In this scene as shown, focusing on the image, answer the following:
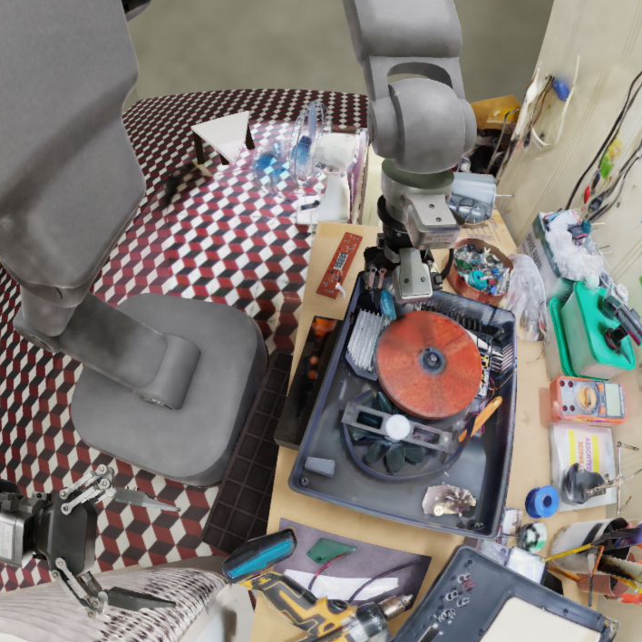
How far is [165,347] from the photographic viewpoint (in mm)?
838

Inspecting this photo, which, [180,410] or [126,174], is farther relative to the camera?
[180,410]

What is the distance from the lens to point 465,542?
0.399m

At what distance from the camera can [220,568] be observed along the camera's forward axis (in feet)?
2.266

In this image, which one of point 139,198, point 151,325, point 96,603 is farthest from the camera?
point 151,325

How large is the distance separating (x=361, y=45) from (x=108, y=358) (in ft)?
2.680

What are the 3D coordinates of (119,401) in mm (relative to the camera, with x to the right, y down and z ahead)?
(-591, 231, 842)

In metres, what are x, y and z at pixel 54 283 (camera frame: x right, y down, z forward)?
(-0.316, -0.050, 0.311)

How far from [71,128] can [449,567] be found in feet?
2.136

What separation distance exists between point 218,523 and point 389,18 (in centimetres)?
87.0

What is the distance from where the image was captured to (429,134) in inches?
9.34

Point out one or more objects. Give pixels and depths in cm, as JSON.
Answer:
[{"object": "desk fan", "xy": [311, 154], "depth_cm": 127.7}, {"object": "yellow cordless drill", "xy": [332, 631], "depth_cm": 30.4}]

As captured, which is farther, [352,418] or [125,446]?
[125,446]

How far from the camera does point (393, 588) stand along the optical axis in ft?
1.222

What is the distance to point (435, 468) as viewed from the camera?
0.408m

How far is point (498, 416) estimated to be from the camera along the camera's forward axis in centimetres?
44.3

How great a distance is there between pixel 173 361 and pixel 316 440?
0.566 m

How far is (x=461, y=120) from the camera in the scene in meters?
0.232
